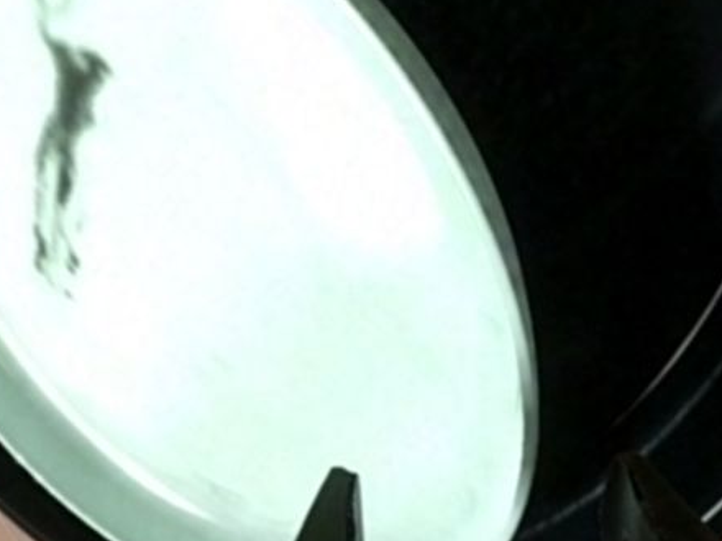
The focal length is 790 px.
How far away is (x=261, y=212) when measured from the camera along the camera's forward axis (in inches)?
5.48

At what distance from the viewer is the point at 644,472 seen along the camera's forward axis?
9.8 centimetres

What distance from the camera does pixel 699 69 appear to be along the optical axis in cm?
11.1

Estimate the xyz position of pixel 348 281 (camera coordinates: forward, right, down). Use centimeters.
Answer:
(13.7, -0.2, 0.2)

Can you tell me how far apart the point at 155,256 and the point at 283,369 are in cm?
3.5

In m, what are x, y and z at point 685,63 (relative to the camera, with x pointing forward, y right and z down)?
(0.112, 0.050, -0.031)

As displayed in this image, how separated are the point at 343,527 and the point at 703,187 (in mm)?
75

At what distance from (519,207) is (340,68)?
0.134 feet

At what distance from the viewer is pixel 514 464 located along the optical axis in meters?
0.125

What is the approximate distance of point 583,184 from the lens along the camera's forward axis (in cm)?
12.7

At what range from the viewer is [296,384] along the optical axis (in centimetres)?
16.0

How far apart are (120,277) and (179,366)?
24 millimetres

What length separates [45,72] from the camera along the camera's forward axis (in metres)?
0.150

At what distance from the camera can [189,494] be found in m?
0.209
